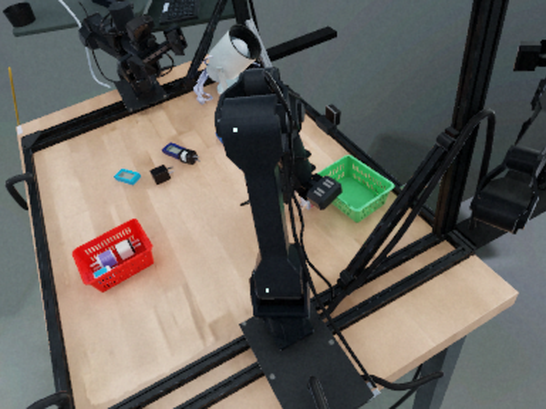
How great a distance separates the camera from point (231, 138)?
493 mm

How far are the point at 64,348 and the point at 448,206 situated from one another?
0.735m

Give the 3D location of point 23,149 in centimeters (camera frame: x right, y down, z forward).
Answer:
(-70.9, -15.6, 123.5)

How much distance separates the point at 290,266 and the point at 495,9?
0.414 meters

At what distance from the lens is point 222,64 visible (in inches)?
48.46

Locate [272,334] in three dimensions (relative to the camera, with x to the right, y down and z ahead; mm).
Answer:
(-1, 213, 708)

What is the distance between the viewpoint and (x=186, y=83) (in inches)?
52.70

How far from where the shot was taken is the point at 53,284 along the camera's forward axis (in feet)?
2.928

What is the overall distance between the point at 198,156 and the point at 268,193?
1.919 ft

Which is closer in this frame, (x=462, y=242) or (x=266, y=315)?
(x=266, y=315)

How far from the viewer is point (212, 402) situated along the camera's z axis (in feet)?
2.226

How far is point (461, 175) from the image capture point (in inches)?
28.16

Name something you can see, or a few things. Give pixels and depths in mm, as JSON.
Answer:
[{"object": "red basket", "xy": [83, 263], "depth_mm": 888}, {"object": "white lamp", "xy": [225, 73], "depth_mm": 1253}, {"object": "purple charger plug", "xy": [113, 260], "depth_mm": 897}, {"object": "green basket", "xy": [356, 200], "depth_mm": 939}]

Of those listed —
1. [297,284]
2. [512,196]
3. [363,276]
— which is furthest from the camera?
[363,276]

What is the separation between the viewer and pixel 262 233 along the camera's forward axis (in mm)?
586

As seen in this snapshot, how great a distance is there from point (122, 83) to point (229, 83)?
36.4 cm

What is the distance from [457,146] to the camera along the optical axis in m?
0.637

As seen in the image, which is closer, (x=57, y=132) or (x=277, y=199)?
(x=277, y=199)
